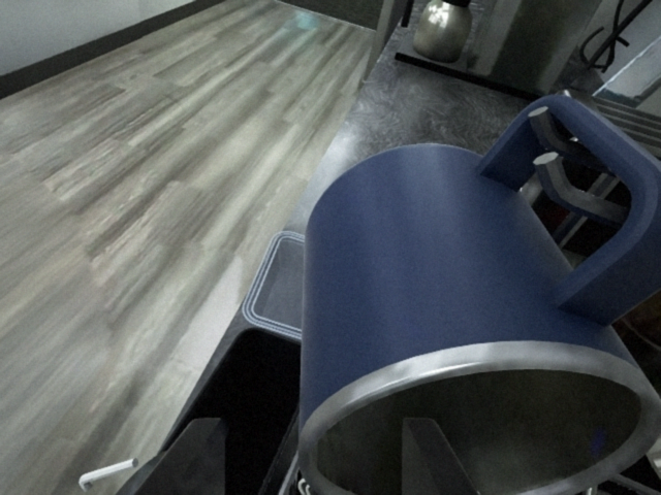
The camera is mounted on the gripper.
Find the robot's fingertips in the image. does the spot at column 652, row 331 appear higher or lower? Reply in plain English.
The spot at column 652, row 331 is higher in the image.

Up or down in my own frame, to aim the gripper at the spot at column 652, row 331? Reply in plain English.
To aim directly at the spot at column 652, row 331, the end effector must shift, in its own frame, down.

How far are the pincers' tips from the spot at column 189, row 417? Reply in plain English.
The spot at column 189, row 417 is located 17 centimetres from the end effector's fingertips.

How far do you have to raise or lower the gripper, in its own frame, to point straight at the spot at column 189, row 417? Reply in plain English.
The gripper's vertical error to the spot at column 189, row 417, expressed in its own frame, is 5 centimetres down.

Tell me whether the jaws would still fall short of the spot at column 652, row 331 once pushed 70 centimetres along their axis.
no

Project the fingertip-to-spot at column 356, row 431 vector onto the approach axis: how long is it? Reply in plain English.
The gripper's remaining advance to be level with the spot at column 356, row 431 is 5 centimetres.

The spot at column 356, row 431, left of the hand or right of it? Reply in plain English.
Horizontally, the spot at column 356, row 431 is offset from the gripper to the right.

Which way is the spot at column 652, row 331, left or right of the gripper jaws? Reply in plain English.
To reach the spot at column 652, row 331, the hand has to go right.

